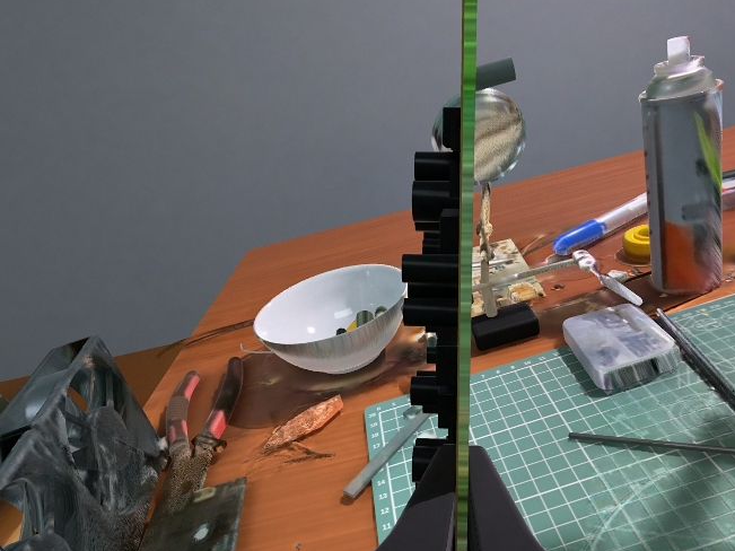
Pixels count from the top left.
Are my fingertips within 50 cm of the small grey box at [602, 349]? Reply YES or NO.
YES
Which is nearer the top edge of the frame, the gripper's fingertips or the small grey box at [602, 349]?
The small grey box at [602, 349] is closer to the top edge than the gripper's fingertips.
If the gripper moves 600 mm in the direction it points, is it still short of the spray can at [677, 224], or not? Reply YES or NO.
NO
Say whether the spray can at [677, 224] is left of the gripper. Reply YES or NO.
NO
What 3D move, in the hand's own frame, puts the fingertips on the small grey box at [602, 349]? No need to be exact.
The fingertips will meet the small grey box at [602, 349] after a gripper-frame move of 8 cm right, 10 cm down and 20 cm forward.
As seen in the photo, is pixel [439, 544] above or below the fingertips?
Pixel [439, 544] appears below the fingertips in the photo.
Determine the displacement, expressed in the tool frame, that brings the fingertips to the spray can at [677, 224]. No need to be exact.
Move 14 cm right, 4 cm down and 27 cm forward.
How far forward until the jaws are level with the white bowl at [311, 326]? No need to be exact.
Around 29 cm to go.
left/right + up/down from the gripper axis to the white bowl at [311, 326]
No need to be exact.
The in-plane displacement from the gripper axis to the white bowl at [311, 326] amounts to 12 cm left and 14 cm down.
